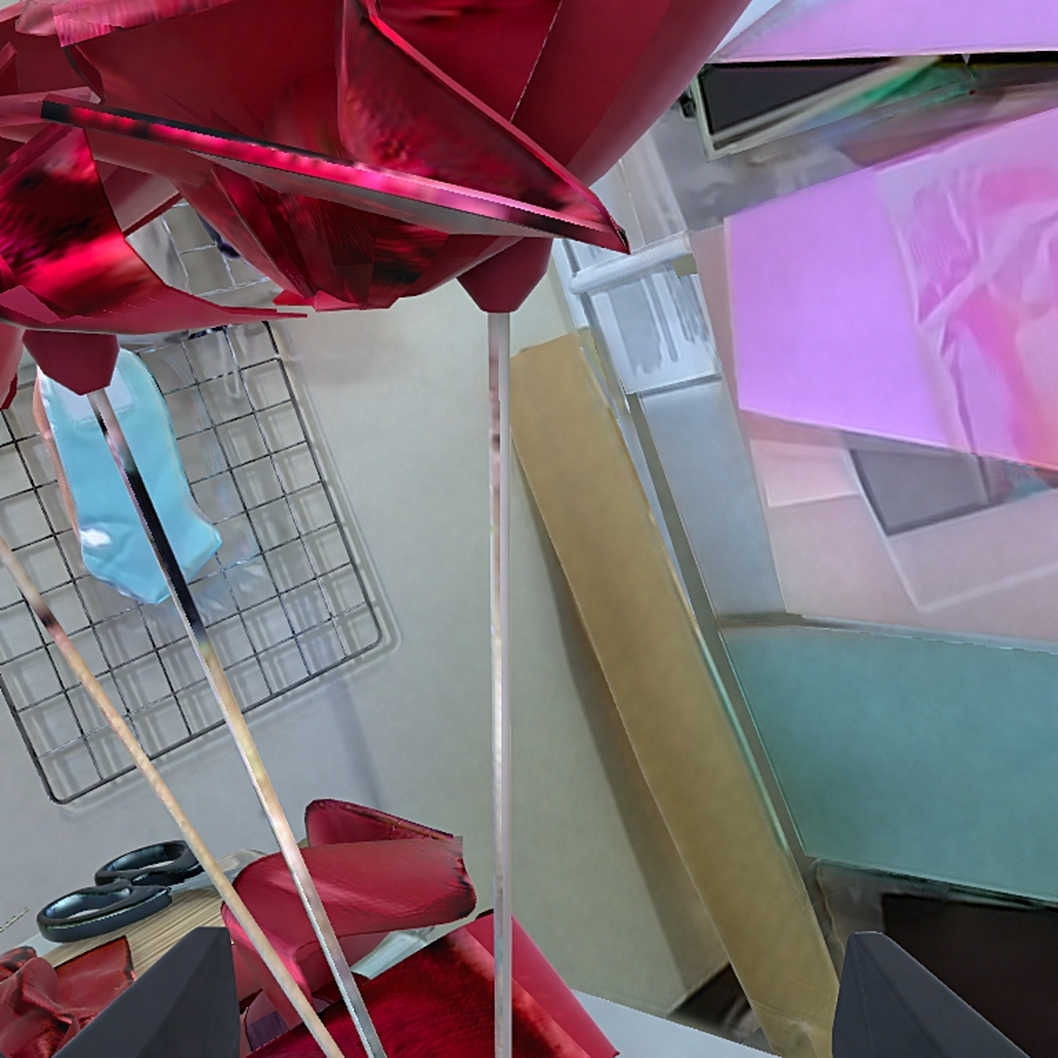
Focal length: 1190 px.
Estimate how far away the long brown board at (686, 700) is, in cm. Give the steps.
Actual span ~ 11.8 cm
Edges: (624, 726), (723, 686)
Span in pixels = sqrt((723 - 624)**2 + (726 - 686)**2) = 107 px
Distance = focal length * actual span / span in pixels = 1190 * 11.8 / 107 = 131.2 cm
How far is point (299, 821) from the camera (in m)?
1.15
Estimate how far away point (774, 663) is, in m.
1.32
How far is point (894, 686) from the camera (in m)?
1.22
